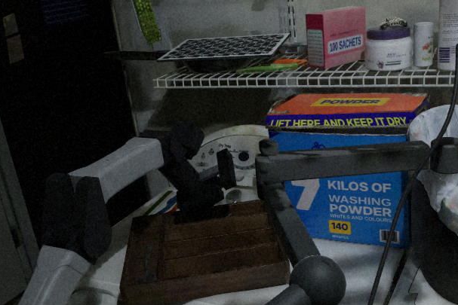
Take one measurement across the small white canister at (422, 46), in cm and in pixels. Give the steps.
True size ≈ 9.7 cm
Opposite edges: (422, 66), (423, 21)
Apparent size = √((423 − 422)² + (66 − 21)²) = 45 px
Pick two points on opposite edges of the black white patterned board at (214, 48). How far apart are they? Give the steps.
True size ≈ 30.2 cm
Opposite edges: (169, 51), (282, 44)
Apparent size = √((282 − 169)² + (51 − 44)²) = 113 px
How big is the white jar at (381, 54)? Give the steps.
True size ≈ 10.4 cm
Opposite edges: (364, 55), (411, 53)
Apparent size = √((411 − 364)² + (55 − 53)²) = 47 px
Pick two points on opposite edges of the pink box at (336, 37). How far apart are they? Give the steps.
True size ≈ 13.2 cm
Opposite edges: (335, 9), (338, 65)
Apparent size = √((338 − 335)² + (65 − 9)²) = 56 px
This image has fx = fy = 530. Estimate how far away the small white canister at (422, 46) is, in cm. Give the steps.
Distance = focal length × true size / apparent size = 530 × 9.7 / 45 = 114.2 cm
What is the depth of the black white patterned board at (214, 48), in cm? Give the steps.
Distance = focal length × true size / apparent size = 530 × 30.2 / 113 = 141.6 cm
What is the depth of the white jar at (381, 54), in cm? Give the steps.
Distance = focal length × true size / apparent size = 530 × 10.4 / 47 = 117.3 cm
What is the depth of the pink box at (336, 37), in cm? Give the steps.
Distance = focal length × true size / apparent size = 530 × 13.2 / 56 = 124.9 cm
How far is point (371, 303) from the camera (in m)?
0.553
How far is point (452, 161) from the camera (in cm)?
62.6
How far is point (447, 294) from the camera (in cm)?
88.8
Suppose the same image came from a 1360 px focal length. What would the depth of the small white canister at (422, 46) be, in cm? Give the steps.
Distance = focal length × true size / apparent size = 1360 × 9.7 / 45 = 293.2 cm
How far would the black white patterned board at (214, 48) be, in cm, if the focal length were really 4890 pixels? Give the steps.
Distance = focal length × true size / apparent size = 4890 × 30.2 / 113 = 1306.9 cm
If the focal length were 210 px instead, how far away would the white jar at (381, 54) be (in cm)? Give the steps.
Distance = focal length × true size / apparent size = 210 × 10.4 / 47 = 46.5 cm
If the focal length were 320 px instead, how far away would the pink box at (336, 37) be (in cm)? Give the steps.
Distance = focal length × true size / apparent size = 320 × 13.2 / 56 = 75.4 cm
